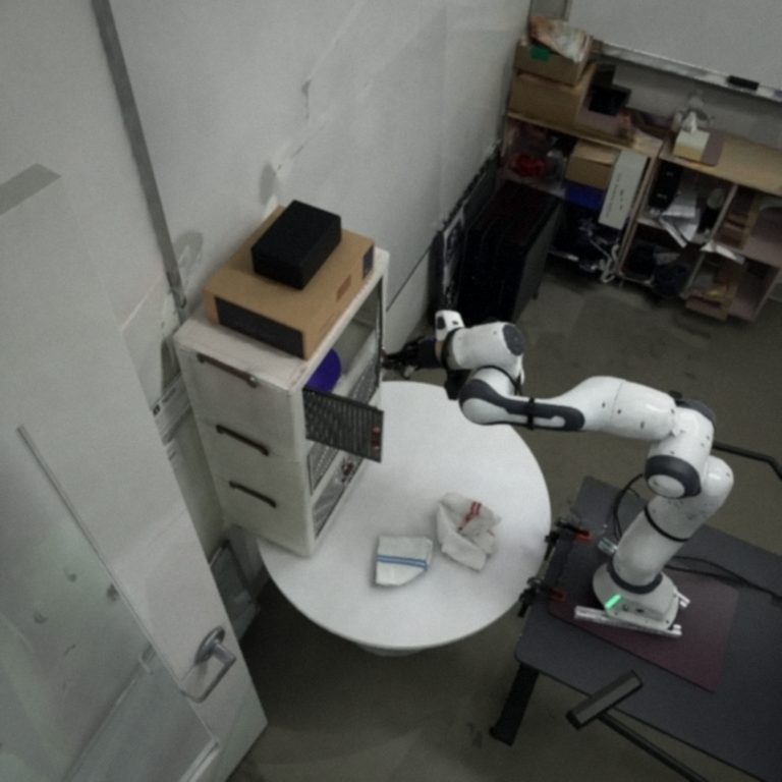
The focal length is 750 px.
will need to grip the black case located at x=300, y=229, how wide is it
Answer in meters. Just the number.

0.14

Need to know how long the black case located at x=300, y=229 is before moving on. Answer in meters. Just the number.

0.19

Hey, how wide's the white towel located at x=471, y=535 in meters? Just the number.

0.19

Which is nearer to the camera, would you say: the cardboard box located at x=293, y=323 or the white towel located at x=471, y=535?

cardboard box

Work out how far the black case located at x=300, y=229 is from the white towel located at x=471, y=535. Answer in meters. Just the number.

1.08

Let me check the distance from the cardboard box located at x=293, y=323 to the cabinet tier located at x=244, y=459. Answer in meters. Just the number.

0.51

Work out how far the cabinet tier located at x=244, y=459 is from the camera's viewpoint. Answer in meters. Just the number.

1.89

